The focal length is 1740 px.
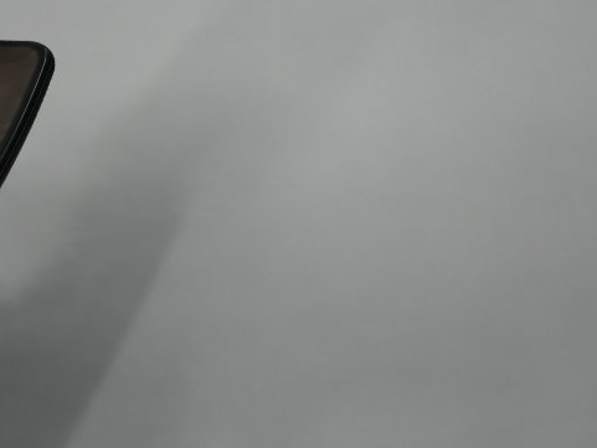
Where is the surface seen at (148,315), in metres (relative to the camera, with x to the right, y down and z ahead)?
(-0.037, 0.023, 0.428)

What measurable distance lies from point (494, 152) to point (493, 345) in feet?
0.310

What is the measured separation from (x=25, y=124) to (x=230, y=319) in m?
0.080

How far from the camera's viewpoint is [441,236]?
0.468 metres

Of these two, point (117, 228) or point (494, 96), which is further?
point (494, 96)

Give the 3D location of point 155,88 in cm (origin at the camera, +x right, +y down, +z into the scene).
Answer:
(-4.3, -4.1, 52.5)

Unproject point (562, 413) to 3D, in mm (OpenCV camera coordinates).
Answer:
(62, 44, 409)

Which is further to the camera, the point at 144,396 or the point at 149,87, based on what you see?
the point at 149,87

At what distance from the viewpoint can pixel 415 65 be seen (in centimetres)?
55.0

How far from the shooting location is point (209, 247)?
45.5cm

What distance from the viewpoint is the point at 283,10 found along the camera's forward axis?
1.890ft

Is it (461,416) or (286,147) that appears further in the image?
(286,147)

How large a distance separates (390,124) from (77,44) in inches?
4.10

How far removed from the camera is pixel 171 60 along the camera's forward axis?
54.1 centimetres

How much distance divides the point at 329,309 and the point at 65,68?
141 mm

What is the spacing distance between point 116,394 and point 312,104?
15.1 centimetres

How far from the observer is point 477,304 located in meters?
0.443

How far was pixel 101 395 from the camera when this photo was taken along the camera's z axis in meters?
0.401

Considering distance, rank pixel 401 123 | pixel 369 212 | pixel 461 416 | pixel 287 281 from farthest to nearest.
pixel 401 123 → pixel 369 212 → pixel 287 281 → pixel 461 416

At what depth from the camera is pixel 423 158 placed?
50.2 cm

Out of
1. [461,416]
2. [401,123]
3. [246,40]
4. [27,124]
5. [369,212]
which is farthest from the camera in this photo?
[246,40]

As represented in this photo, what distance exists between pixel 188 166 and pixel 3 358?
100mm

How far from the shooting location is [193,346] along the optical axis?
419 millimetres
